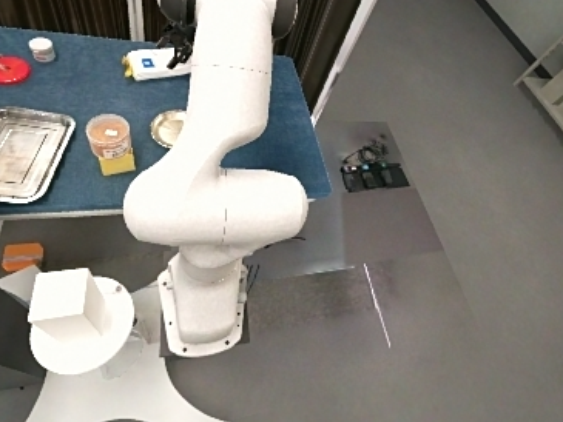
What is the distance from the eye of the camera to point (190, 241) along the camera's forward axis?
0.484m

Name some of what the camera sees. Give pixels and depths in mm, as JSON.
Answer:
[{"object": "red disc", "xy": [8, 73], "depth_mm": 899}, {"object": "black electronics", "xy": [370, 177], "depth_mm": 2009}, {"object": "silver metal tray", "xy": [8, 171], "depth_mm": 807}, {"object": "orange box", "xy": [11, 254], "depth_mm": 1381}]

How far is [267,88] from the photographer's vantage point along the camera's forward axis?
0.459 m

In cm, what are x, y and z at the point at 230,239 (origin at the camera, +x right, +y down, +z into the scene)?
(-7.1, 3.6, 49.7)

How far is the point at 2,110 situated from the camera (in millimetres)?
850

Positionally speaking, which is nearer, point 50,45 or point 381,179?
point 50,45

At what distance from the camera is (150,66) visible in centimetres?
98.1

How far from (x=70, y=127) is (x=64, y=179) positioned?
14.1 centimetres

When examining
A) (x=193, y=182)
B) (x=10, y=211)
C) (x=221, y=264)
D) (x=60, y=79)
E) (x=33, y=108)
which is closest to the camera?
(x=193, y=182)

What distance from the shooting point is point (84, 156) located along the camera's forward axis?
2.843 ft

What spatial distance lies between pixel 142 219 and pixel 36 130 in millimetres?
626

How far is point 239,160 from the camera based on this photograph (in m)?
0.970

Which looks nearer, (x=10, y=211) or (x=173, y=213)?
(x=173, y=213)

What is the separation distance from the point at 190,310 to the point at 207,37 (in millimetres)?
487

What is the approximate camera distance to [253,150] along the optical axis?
99.8 centimetres

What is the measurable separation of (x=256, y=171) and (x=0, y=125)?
73.0cm

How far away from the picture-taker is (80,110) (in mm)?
920

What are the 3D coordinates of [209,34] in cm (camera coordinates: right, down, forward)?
(-9.4, -22.2, 41.3)
